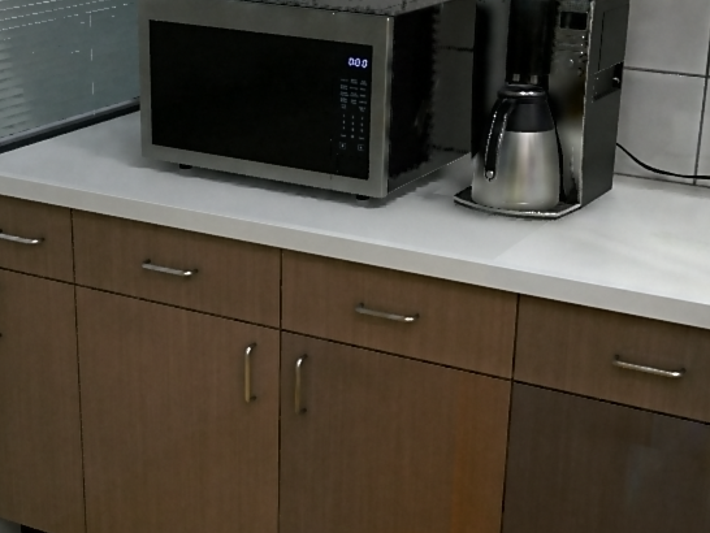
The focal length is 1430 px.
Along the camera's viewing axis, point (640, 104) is 2.68m out.
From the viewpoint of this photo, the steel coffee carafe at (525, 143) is 2.41m away.
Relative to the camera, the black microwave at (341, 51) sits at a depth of 2.41m.
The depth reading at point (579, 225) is 2.41m.
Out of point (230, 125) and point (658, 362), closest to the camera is point (658, 362).
